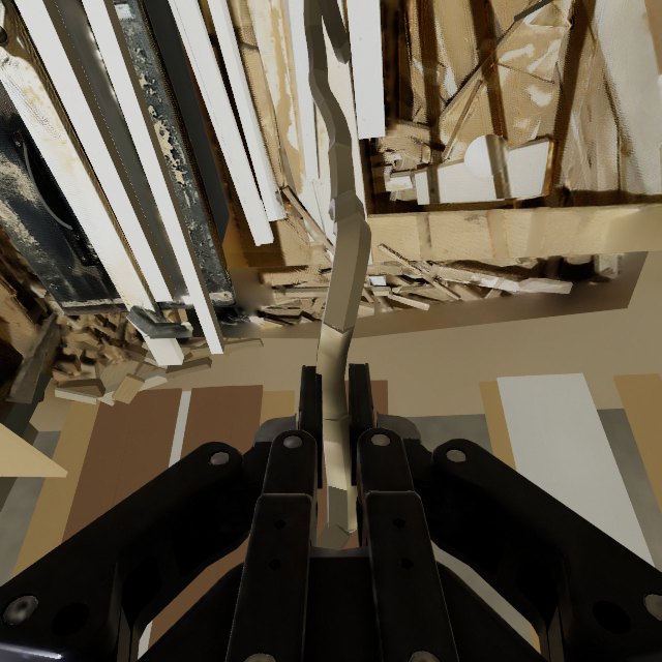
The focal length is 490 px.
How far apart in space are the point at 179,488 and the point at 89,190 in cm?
70.9

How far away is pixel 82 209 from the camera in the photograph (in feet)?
2.377

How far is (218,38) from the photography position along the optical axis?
0.736 metres

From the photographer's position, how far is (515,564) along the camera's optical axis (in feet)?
0.355

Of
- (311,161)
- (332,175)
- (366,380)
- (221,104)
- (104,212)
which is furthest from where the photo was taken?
(311,161)

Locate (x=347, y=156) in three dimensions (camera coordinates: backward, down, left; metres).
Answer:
(-0.199, -0.071, -0.007)

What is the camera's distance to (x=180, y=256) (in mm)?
775

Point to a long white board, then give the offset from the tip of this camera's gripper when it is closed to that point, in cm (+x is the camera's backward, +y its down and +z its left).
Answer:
[89,205], offset (-54.8, -20.6, 35.9)

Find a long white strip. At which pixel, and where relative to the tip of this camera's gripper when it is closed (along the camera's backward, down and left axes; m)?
(81, 103), offset (-0.431, -0.301, 0.311)

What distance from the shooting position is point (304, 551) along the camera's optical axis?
92 mm

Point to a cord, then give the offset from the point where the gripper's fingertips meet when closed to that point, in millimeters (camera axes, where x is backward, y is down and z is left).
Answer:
(328,355), offset (17, -13, 2)

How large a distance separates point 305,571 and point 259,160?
0.875 meters

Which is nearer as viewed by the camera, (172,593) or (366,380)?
(172,593)

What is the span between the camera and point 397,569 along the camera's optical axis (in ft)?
0.289

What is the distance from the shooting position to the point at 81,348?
73.83 inches

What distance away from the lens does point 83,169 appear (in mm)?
676

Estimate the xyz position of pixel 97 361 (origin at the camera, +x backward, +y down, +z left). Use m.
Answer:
(-1.916, 0.120, 0.918)

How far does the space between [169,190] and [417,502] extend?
2.242 ft

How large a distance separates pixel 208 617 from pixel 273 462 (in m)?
0.038

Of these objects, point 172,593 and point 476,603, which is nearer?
point 476,603
